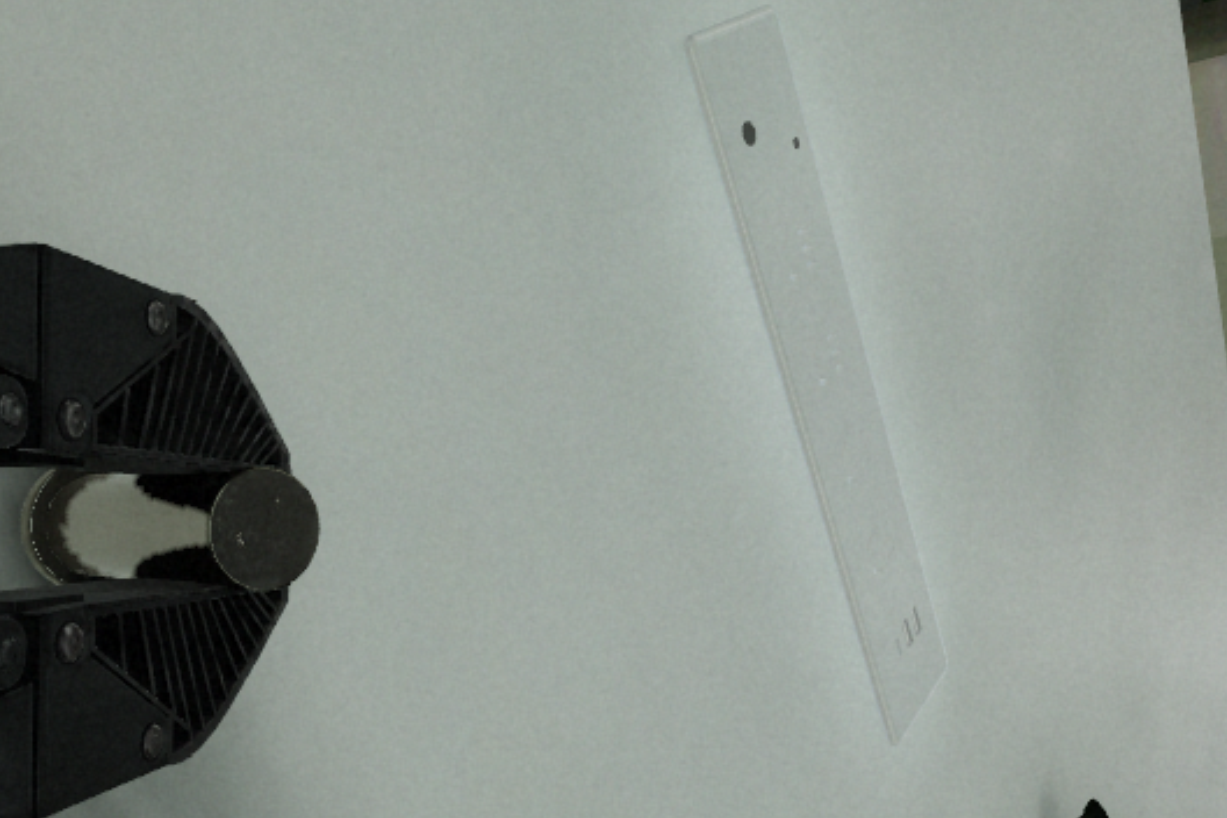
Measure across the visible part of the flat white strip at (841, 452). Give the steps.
True span ~ 28.8 cm
Edge pixels: (727, 21), (913, 720)
Span in the image = sqrt((913 - 727)**2 + (720 - 21)**2) = 723 px
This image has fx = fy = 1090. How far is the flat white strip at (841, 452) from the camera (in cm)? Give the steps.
Depth = focal length * true span / span in the image = 1090 * 28.8 / 723 = 43.4 cm
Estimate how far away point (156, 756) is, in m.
0.149
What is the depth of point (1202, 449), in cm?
84.2
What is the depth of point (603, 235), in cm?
32.5
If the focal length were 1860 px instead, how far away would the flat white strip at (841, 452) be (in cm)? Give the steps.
Depth = focal length * true span / span in the image = 1860 * 28.8 / 723 = 74.1 cm
